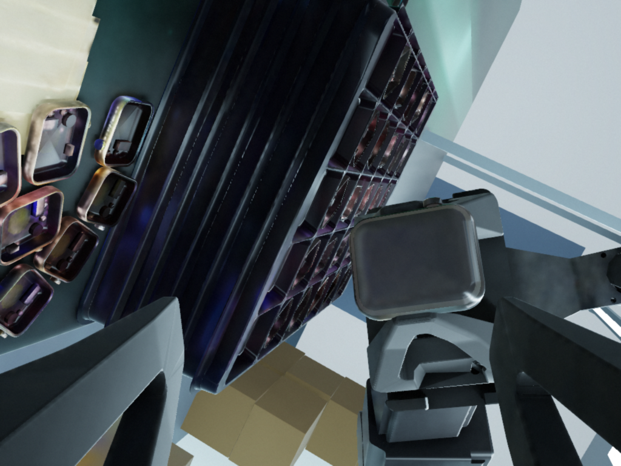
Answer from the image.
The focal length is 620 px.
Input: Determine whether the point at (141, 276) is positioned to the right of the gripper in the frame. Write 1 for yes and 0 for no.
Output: 0
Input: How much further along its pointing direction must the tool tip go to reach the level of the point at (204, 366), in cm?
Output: 24.5 cm
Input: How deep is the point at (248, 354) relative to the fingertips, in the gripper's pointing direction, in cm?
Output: 31.4 cm
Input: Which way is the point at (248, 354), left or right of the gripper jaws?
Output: left
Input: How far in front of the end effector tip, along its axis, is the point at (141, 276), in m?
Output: 0.287 m
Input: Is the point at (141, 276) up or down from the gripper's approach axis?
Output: down
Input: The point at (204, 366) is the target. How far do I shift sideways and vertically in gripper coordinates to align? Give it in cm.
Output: left: 7.9 cm and down: 21.4 cm
